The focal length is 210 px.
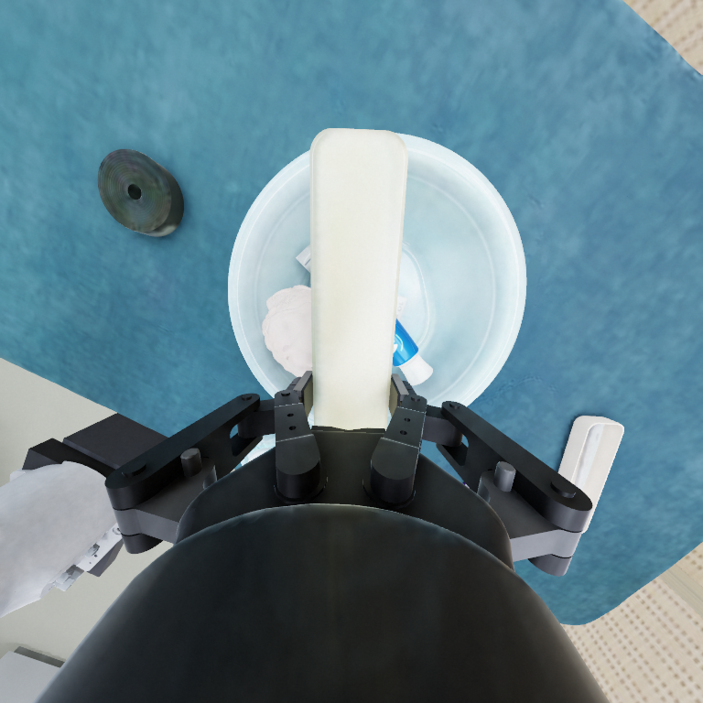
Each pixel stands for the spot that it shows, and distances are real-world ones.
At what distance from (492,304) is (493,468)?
0.168 m

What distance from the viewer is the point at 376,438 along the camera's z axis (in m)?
0.081

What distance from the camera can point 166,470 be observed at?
65mm

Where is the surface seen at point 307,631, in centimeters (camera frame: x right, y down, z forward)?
(-0.4, 2.2, 1.7)

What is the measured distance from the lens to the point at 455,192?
6.67 inches

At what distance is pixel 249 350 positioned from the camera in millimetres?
192

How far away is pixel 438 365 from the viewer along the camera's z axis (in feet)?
0.811

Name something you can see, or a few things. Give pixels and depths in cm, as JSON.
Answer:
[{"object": "black round disc", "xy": [142, 203], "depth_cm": 23.3}]

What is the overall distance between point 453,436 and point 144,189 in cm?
37.4

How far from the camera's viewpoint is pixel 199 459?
0.071 meters

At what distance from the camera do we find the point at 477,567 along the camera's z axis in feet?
0.080

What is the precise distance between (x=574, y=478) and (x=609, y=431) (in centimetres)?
9.1

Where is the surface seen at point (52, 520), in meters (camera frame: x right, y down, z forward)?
(-0.388, 0.219, 0.273)

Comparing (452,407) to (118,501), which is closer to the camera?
(118,501)

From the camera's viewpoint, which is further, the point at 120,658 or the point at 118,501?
the point at 118,501

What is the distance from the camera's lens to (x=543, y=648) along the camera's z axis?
0.020m

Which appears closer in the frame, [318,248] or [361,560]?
[361,560]

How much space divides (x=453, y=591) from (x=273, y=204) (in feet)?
0.699
